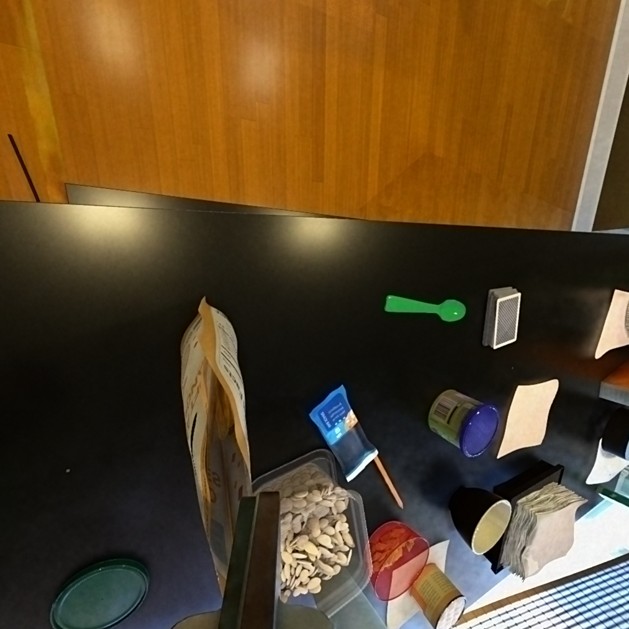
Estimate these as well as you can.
From the lens, pixel column 402, row 603 is about 53.5 cm away.
The blue snack packet at column 336, row 425 has a depth from the camera of 34.1 cm.
Of the green round lid at column 76, row 608 and the blue lidded tub at column 451, row 423, the lower depth value goes to the green round lid.
In camera coordinates, the cards at column 505, row 312 has a depth of 48.5 cm.
The distance of the green round lid at column 76, row 608 from pixel column 402, row 603 is about 60.4 cm.
Of pixel column 447, row 436 and pixel column 126, row 552, the camera is closer to pixel column 126, row 552.
In the depth comparison of pixel column 326, row 256 and pixel column 551, row 520, the closer one is pixel column 326, row 256.
Going straight from the cards at column 505, row 312 to the blue lidded tub at column 451, row 423 covers 21.4 cm.
